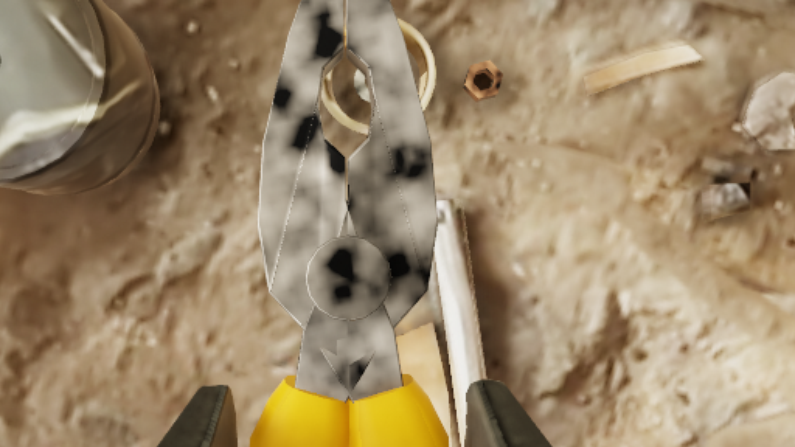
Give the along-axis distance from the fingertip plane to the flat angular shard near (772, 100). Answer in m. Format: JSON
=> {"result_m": 0.17}
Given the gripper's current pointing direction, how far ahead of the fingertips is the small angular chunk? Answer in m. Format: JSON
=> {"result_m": 0.14}
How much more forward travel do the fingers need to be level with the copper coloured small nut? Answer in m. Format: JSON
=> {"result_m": 0.17}
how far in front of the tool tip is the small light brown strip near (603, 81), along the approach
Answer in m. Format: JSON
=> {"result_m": 0.17}
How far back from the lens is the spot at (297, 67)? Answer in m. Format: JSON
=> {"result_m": 0.10}
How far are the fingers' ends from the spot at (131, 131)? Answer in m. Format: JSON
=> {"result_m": 0.15}
